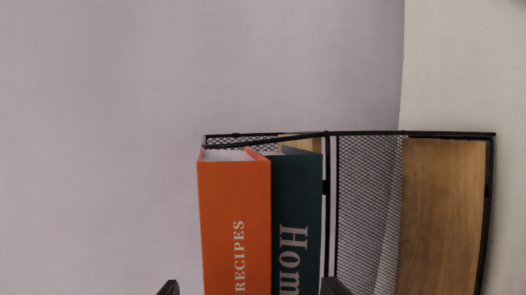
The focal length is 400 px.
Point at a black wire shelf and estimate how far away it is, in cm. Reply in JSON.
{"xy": [443, 217], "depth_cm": 35.6}
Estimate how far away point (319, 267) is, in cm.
26.8
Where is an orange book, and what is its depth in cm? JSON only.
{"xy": [237, 274], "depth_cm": 22.7}
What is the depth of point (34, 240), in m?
0.551
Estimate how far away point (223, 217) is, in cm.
22.2
